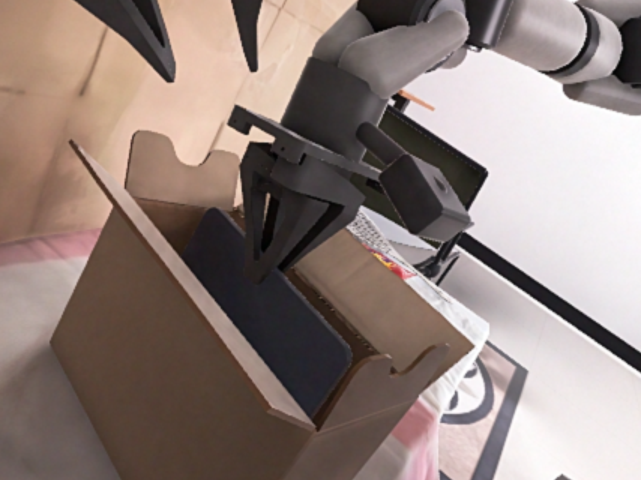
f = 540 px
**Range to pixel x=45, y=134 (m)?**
0.462 m.

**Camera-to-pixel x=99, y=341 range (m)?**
0.370 m.

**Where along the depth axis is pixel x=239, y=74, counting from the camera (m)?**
0.629 m.

